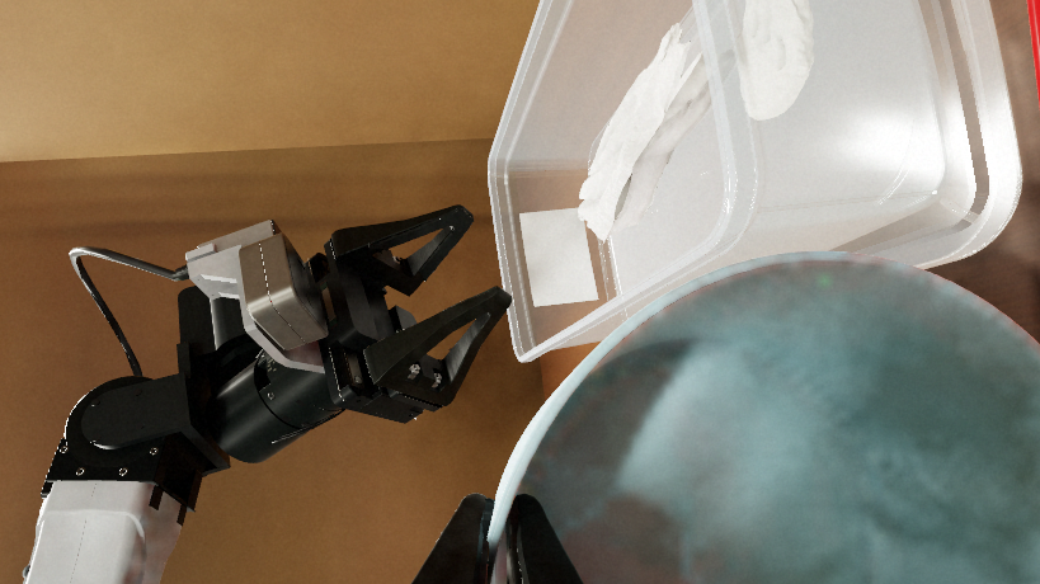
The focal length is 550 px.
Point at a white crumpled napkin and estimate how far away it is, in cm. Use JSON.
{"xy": [672, 108], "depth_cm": 31.3}
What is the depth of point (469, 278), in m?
0.773
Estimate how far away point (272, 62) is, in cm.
57.3
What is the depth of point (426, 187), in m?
0.780
